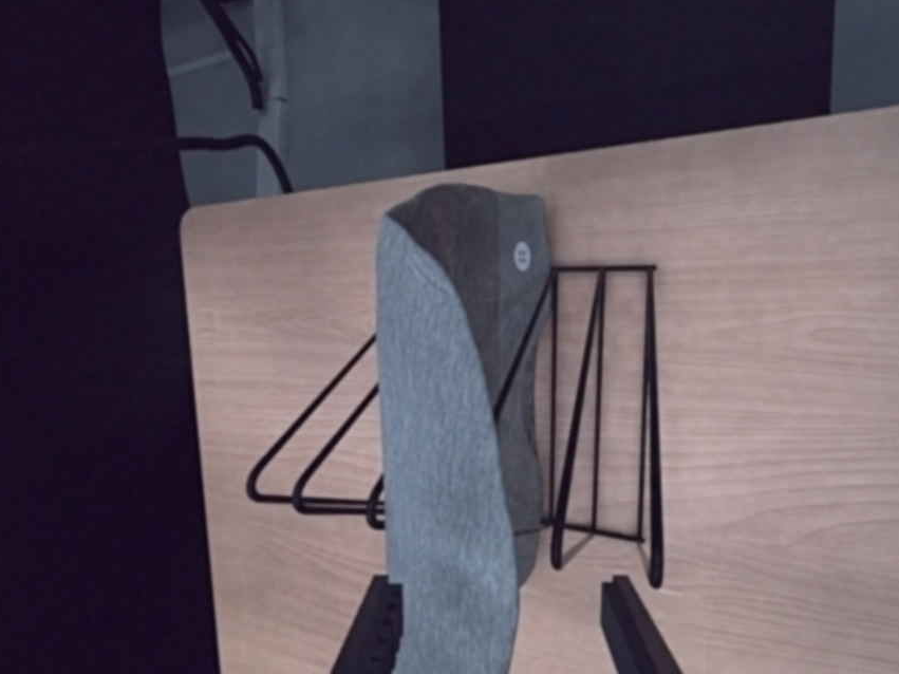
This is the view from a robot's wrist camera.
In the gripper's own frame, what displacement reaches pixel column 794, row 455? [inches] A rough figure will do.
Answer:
right by 7 inches, down by 1 inch, forward by 6 inches
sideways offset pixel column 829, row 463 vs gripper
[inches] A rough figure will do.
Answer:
right by 8 inches
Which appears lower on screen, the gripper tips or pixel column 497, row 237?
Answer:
the gripper tips
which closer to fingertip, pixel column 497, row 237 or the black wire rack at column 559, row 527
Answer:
the black wire rack at column 559, row 527
